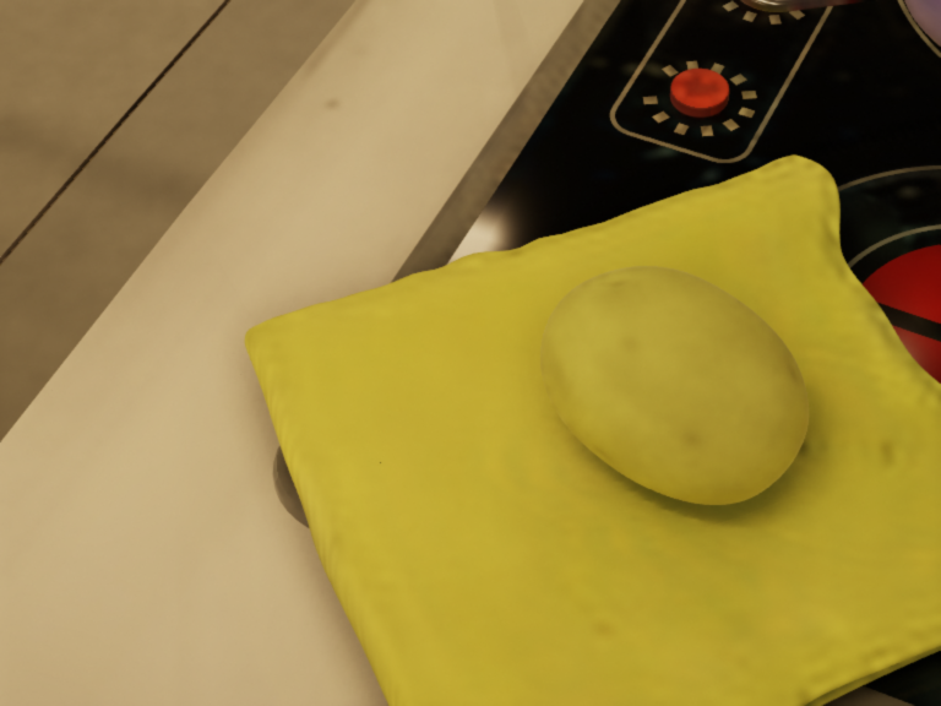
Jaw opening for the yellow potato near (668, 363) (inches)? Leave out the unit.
1.7
